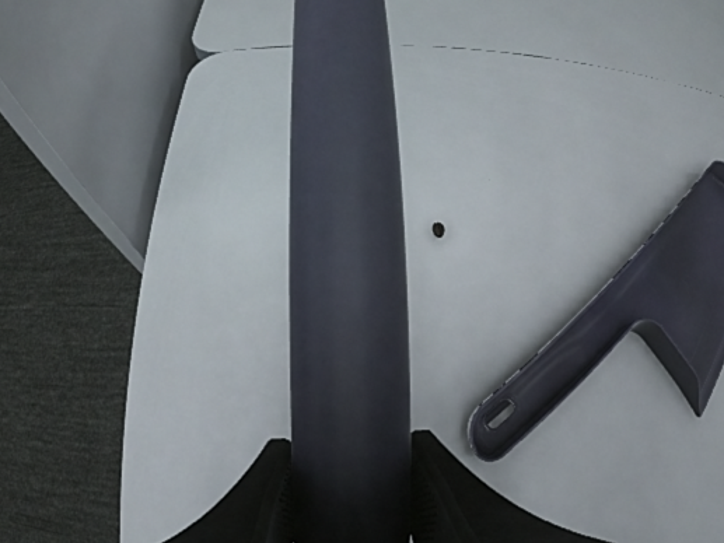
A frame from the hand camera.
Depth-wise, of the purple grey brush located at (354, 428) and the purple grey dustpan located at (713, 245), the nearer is the purple grey brush.
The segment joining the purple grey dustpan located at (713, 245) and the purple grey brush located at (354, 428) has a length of three hundred fifty-nine millimetres.
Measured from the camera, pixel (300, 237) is one hundred four millimetres away.
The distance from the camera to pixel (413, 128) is three hundred thirty-five millimetres.
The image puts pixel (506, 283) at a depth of two hundred eighty-five millimetres.
